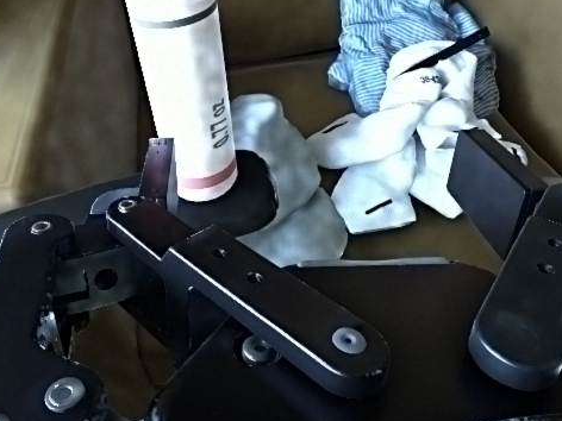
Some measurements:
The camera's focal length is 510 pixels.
How far is the white bottle at 183,26 from where the picture was taken? Report lengths in inches. Format: JSON
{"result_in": 8.0}
I need the depth offset of pixel 399,113 relative to pixel 52,327, please. Report lengths in inches. Format: JSON
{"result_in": 21.6}
Is pixel 29,169 located more distant from the camera compared to pixel 524,301? Format: JSON
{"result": true}
Can you tell if pixel 300,295 is more than 8in away from the camera? Format: JSON
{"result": false}
